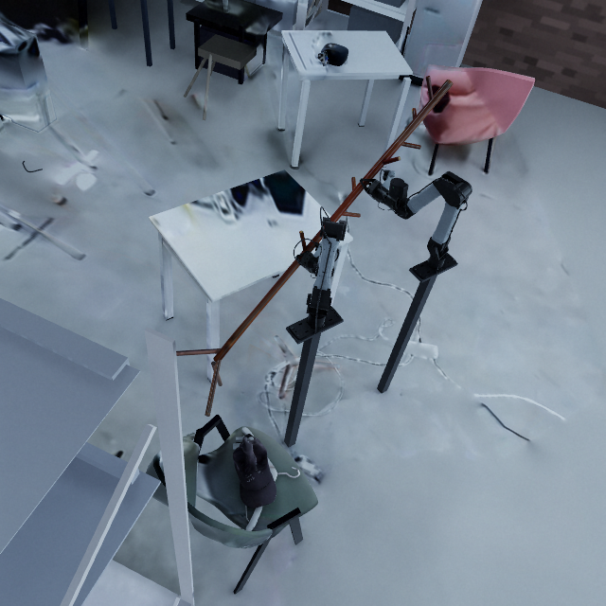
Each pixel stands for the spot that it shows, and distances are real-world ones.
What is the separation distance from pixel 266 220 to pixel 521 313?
1842 mm

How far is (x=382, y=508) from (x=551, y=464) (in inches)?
38.26

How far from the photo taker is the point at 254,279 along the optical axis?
2591 millimetres

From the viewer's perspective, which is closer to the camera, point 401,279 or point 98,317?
point 98,317

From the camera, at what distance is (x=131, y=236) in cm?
370.1

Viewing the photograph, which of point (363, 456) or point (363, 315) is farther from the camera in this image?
point (363, 315)

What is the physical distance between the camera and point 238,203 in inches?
114.46

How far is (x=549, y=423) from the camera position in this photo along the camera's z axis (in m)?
3.161

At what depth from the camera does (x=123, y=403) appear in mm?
2940

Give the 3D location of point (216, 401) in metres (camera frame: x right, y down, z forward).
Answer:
(-0.457, 0.517, 3.012)

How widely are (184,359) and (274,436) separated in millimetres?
673

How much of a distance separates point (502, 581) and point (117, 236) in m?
2.913

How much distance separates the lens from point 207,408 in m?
2.459

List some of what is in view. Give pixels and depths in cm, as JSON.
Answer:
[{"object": "white table", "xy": [267, 230], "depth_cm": 280.5}, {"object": "grey cap", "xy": [252, 497], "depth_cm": 220.5}, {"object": "green chair", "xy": [204, 471], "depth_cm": 230.9}, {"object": "brown wooden coat rack", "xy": [248, 322], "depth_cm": 255.3}]

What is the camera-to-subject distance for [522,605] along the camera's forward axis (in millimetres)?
2540

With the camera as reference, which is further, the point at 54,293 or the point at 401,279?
the point at 401,279

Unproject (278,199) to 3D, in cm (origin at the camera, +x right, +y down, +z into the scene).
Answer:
(-12.5, -53.8, 296.3)

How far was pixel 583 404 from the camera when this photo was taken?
10.724 ft
